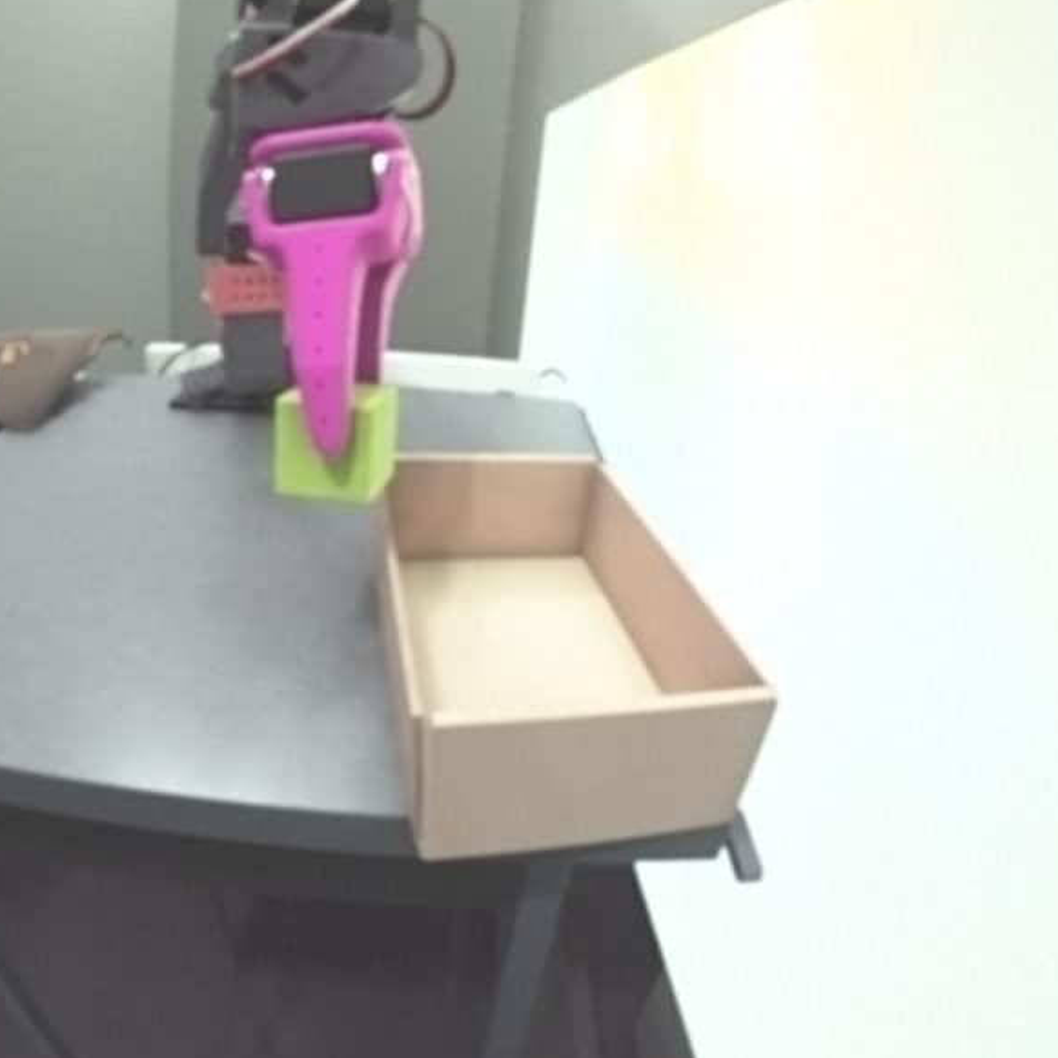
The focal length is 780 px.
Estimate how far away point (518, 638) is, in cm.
30.0
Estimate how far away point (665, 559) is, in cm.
27.3
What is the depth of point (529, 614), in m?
0.315
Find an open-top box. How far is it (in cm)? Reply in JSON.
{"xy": [569, 740], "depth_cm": 19.1}
